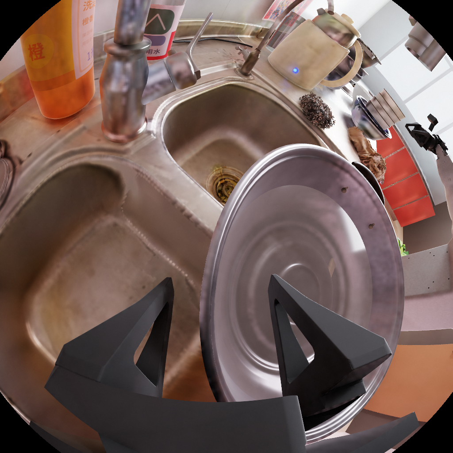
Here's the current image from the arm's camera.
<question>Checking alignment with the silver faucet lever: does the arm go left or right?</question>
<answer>left</answer>
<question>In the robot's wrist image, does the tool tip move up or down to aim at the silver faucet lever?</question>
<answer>up</answer>
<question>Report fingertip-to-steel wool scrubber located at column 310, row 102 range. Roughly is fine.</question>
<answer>0.40 metres</answer>
